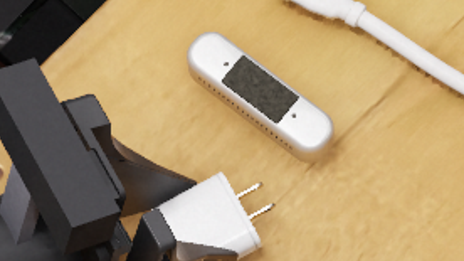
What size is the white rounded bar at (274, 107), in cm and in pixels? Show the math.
Real size ≈ 9.2 cm
Endpoints: (190, 44), (330, 149)
Size in pixels = sqrt((330 - 190)^2 + (149 - 44)^2) = 175 px
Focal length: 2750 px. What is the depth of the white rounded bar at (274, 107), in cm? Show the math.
Depth = focal length * real size / size in pixels = 2750 * 9.2 / 175 = 144.6 cm
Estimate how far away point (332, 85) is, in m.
1.461
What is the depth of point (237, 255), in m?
1.414
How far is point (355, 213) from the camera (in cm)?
144.1
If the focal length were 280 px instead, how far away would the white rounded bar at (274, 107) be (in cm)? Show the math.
Depth = focal length * real size / size in pixels = 280 * 9.2 / 175 = 14.7 cm
